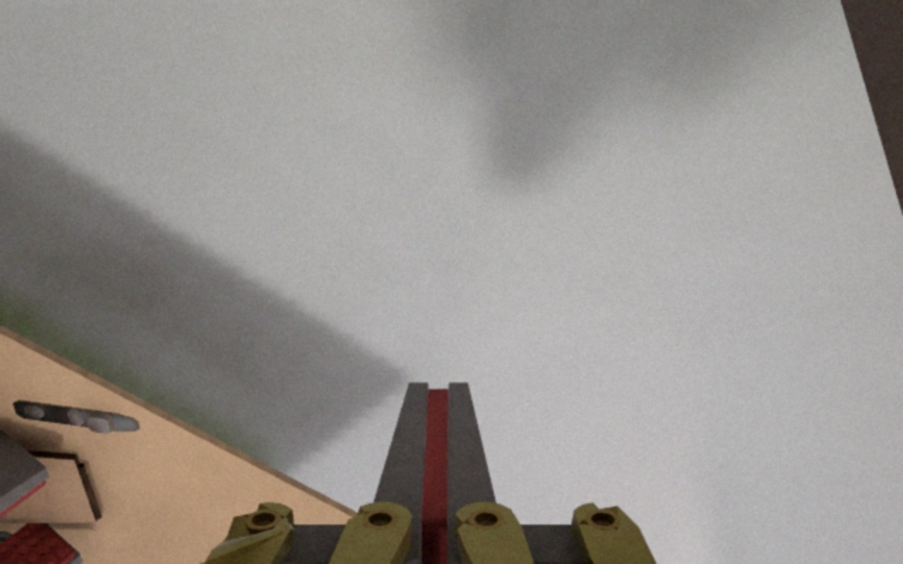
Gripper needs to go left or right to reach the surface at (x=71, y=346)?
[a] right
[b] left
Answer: b
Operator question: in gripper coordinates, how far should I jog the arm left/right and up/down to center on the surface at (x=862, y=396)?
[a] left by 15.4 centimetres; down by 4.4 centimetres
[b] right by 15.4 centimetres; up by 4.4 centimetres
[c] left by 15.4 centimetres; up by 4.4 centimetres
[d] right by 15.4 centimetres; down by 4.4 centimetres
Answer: d
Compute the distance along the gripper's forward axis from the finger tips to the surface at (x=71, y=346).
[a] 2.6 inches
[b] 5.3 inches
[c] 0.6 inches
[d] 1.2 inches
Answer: b
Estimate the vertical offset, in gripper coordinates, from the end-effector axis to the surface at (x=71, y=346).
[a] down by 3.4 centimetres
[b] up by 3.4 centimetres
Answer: a
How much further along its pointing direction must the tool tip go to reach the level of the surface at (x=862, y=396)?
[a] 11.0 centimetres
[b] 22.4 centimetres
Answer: a
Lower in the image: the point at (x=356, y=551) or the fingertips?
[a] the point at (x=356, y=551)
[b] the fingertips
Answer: a
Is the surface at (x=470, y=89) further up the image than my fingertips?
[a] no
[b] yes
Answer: b
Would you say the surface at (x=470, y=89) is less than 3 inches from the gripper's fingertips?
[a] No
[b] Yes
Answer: a
